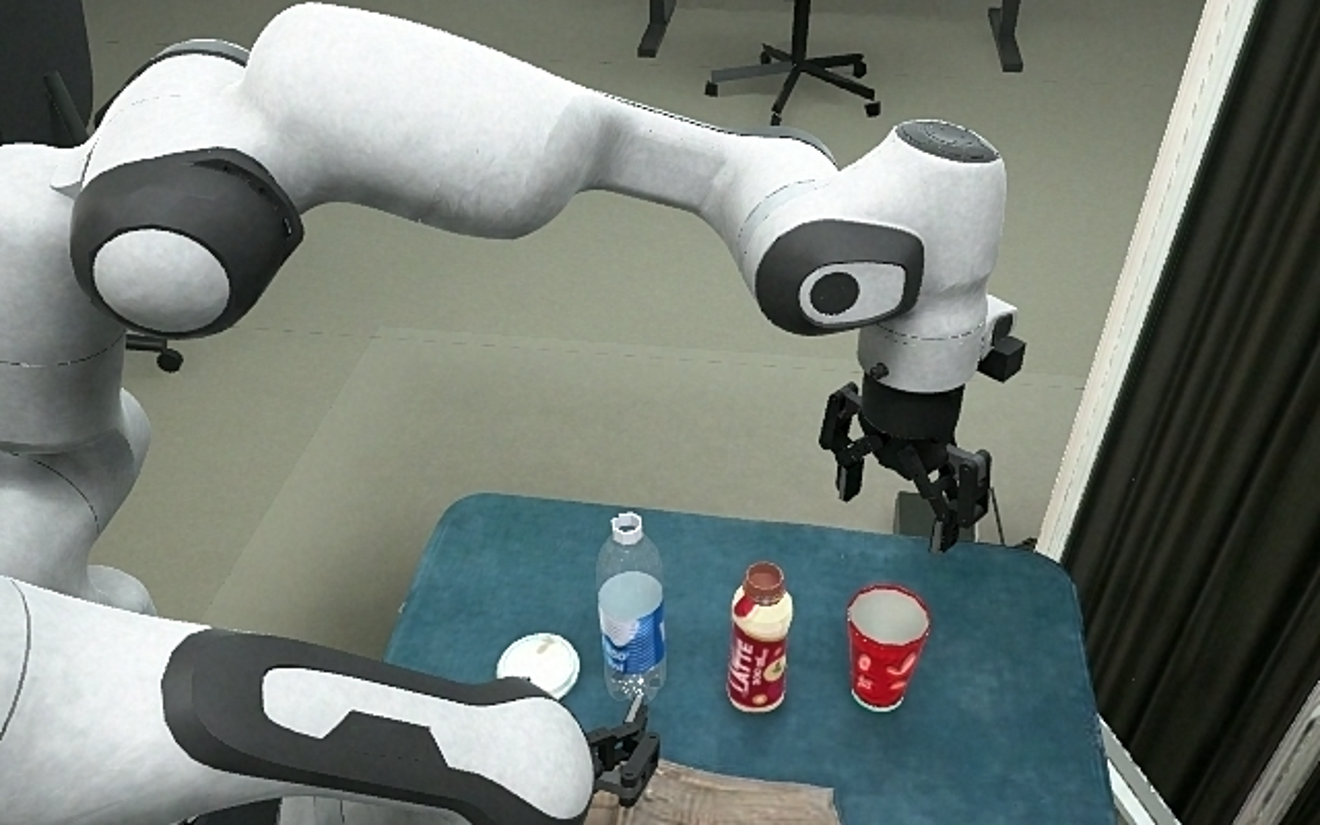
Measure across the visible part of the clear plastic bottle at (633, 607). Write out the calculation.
Physical span ≈ 6.0 cm
Endpoints: (598, 609), (663, 607)
Span in the image = √((663 - 598)² + (609 - 607)²) = 65 px
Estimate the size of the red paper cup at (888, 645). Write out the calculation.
Physical span ≈ 12.2 cm
Endpoints: (888, 585), (888, 711)
Span in the image = 711 - 585 = 126 px
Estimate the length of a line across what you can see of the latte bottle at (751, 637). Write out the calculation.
Physical span ≈ 4.9 cm
Endpoints: (732, 636), (785, 639)
Span in the image = √((785 - 732)² + (639 - 636)²) = 53 px
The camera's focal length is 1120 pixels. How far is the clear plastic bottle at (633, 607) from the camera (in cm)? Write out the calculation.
Depth = focal length · physical span / span in the image = 1120 · 6.0 / 65 = 103.4 cm
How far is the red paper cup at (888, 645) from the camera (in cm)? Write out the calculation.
Depth = focal length · physical span / span in the image = 1120 · 12.2 / 126 = 108.4 cm
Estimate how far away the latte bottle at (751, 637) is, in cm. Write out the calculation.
Depth = focal length · physical span / span in the image = 1120 · 4.9 / 53 = 103.5 cm
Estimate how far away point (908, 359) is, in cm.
78.2
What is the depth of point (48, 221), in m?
0.63
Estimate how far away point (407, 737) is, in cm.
51.4
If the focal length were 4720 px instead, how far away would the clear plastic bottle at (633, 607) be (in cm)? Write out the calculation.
Depth = focal length · physical span / span in the image = 4720 · 6.0 / 65 = 435.7 cm
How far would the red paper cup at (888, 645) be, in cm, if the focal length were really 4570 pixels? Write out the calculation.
Depth = focal length · physical span / span in the image = 4570 · 12.2 / 126 = 442.5 cm
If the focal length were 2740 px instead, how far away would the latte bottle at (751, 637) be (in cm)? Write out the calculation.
Depth = focal length · physical span / span in the image = 2740 · 4.9 / 53 = 253.3 cm
